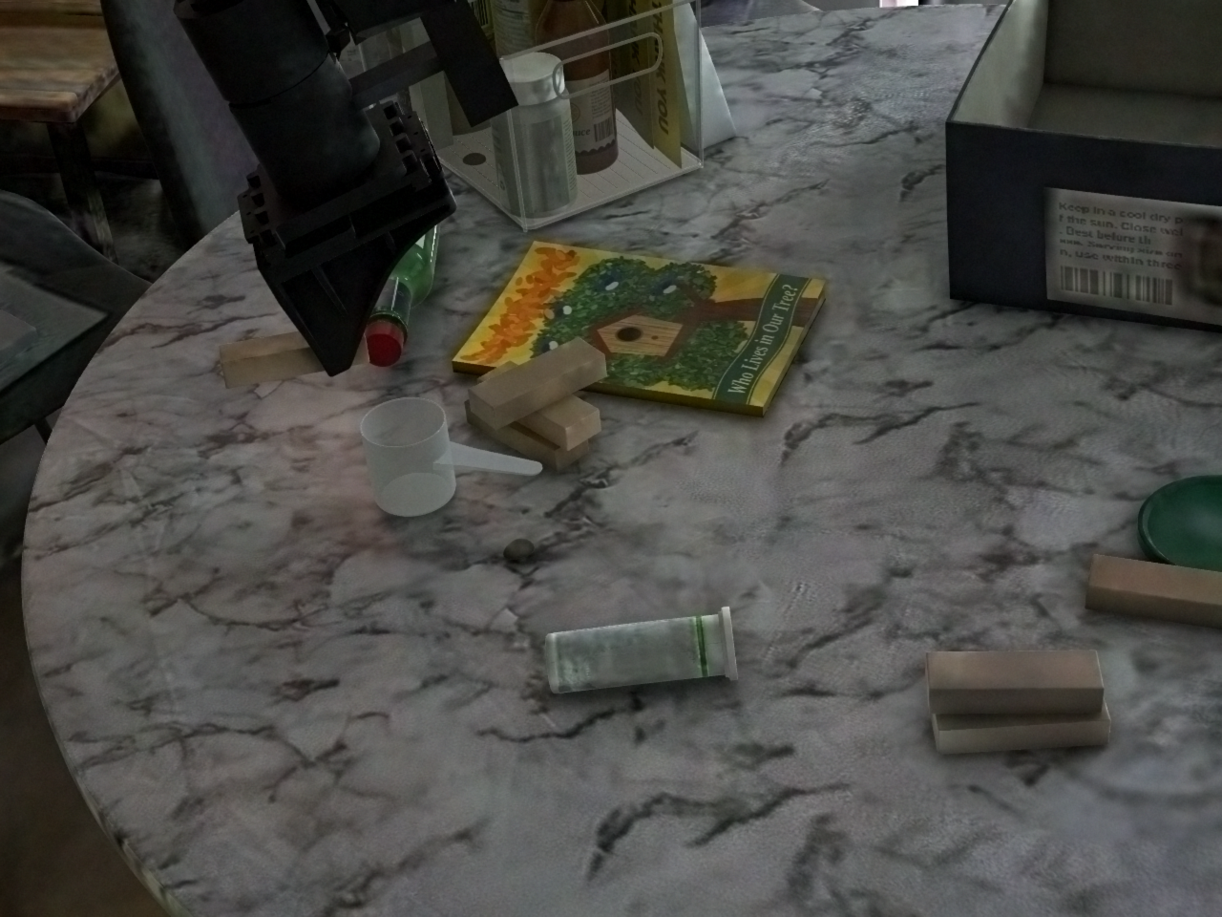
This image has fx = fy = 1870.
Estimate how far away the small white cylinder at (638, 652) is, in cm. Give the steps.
True span: about 8.1 cm
Opposite edges: (546, 663), (721, 644)
Span in pixels = sqrt((721 - 546)^2 + (663 - 644)^2) = 176 px
Depth = focal length * true span / span in pixels = 1870 * 8.1 / 176 = 86.1 cm
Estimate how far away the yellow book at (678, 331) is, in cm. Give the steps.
True span: about 19.3 cm
Opposite edges: (494, 304), (798, 349)
Span in pixels = sqrt((798 - 494)^2 + (349 - 304)^2) = 307 px
Depth = focal length * true span / span in pixels = 1870 * 19.3 / 307 = 117.6 cm
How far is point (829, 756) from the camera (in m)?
0.833
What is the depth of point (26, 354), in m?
1.757
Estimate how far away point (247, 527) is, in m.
1.002
